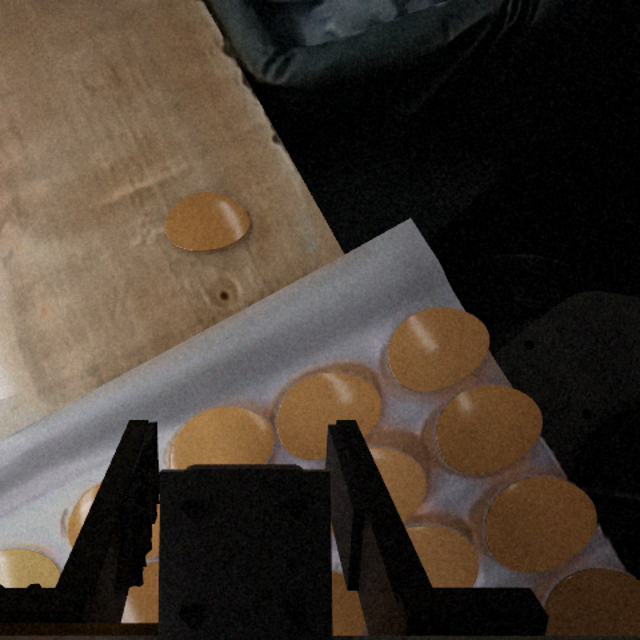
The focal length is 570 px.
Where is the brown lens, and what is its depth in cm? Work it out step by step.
Location: (534, 526)
Edge pixels: (486, 540), (593, 504)
Span in pixels = √((593 - 486)² + (540 - 504)²) = 113 px
Actual span ≈ 4.9 cm
Depth = focal length × actual span / span in pixels = 570 × 4.9 / 113 = 24.7 cm
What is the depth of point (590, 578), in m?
0.24
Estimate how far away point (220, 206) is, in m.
0.34
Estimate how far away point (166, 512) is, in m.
0.09
